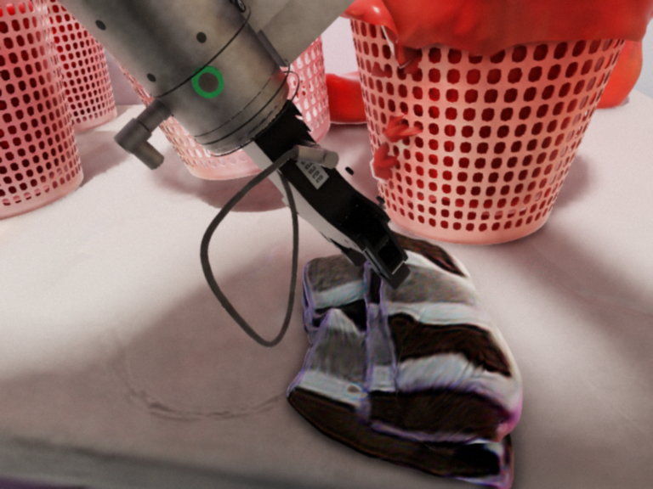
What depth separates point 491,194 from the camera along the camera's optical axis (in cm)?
43.3

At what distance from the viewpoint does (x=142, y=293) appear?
431 mm

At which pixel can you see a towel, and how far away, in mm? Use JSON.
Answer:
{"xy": [432, 405], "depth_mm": 281}

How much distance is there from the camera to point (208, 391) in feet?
1.06

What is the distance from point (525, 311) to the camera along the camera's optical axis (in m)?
0.38

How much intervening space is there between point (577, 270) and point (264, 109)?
35.3 centimetres

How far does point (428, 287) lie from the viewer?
337 millimetres

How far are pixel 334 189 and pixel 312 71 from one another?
11.12 inches

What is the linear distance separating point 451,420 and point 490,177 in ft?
0.80

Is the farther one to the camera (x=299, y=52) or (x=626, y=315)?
(x=626, y=315)

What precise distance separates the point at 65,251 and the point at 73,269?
4.7 cm

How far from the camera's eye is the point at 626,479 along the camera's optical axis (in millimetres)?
256

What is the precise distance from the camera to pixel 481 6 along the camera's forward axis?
0.31 m

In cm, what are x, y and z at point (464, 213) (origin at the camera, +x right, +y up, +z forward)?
(13.8, 3.1, 43.5)

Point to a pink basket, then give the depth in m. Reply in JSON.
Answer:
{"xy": [19, 208], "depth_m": 0.591}

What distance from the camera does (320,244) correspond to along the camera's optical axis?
484mm

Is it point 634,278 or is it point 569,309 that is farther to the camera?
point 634,278

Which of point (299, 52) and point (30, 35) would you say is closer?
point (299, 52)

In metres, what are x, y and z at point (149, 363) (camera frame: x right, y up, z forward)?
(-0.143, -0.096, 0.352)
